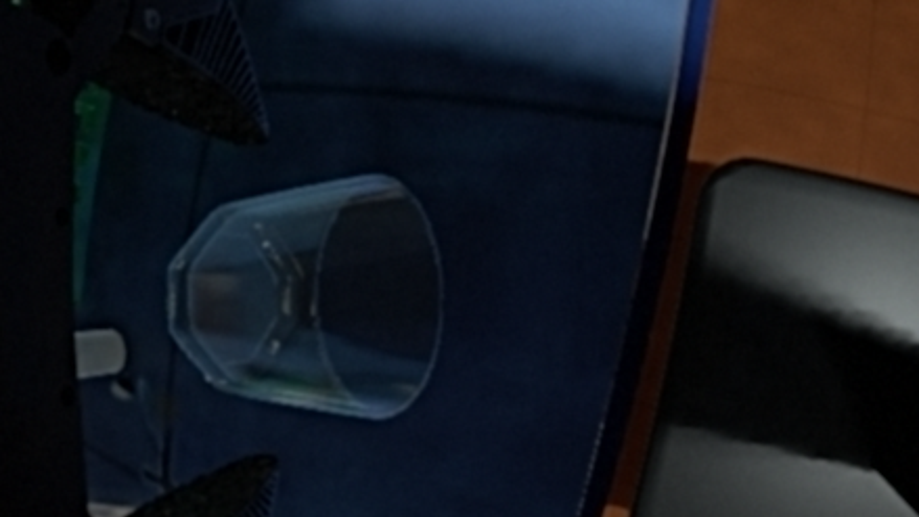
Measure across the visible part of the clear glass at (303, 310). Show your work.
Actual size ≈ 6.6 cm
Edge pixels: (292, 403), (319, 184)
Apparent size = √((319 − 292)² + (403 − 184)²) = 221 px
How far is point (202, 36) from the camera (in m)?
0.123
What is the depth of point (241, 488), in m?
0.146
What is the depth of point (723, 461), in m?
0.731
